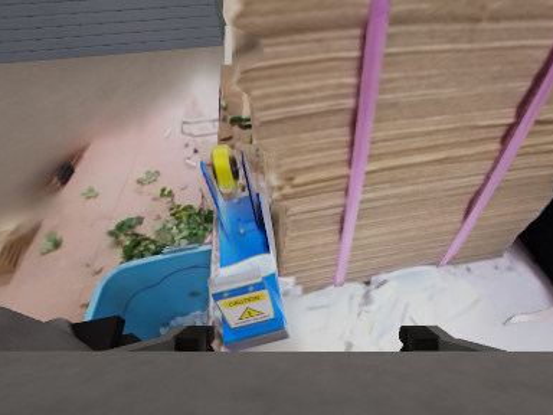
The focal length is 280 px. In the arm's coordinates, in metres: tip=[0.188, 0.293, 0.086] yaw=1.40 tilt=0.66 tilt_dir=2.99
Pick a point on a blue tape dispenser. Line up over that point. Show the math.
Blue tape dispenser: pixel (249, 274)
Where the gripper would land: (311, 409)
Gap right in the picture: about -0.045 m
Gap up in the picture: about 0.066 m
Picture right, in the arm's axes = (cos(yaw), sin(yaw)) = (cos(1.40), sin(1.40)) = (0.170, 0.985)
Picture up, in the arm's axes = (-sin(yaw), cos(yaw)) = (-0.985, 0.170)
Move = gap right * picture right + gap up * picture up = -0.045 * (0.170, 0.985) + 0.066 * (-0.985, 0.170) = (-0.073, -0.033) m
Goal = tip + move = (0.188, 0.293) + (-0.073, -0.033) = (0.115, 0.260) m
Length of the move = sqrt((-0.073)^2 + (-0.033)^2) = 0.080 m
Lined up before the move (within 0.02 m)? 0.080 >= 0.02, so no
